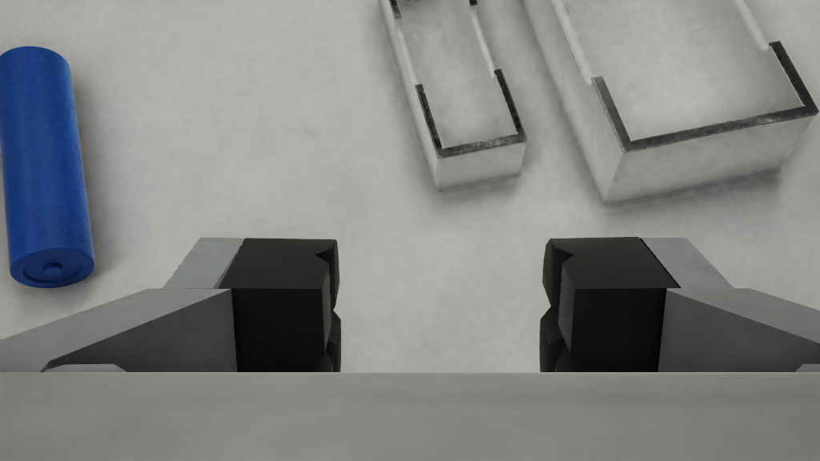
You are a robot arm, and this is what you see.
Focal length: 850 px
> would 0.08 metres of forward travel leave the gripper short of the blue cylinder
no
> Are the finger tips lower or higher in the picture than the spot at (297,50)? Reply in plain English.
In the picture, the finger tips appear lower than the spot at (297,50).
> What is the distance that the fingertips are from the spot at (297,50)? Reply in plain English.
Distance from the claw tips to the spot at (297,50) is estimated at 0.110 metres.
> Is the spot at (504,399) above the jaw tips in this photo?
No.
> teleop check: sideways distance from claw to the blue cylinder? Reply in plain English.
The left/right gap between the gripper fingers and the blue cylinder measures 0.069 metres left.
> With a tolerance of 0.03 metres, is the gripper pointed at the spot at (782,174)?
no
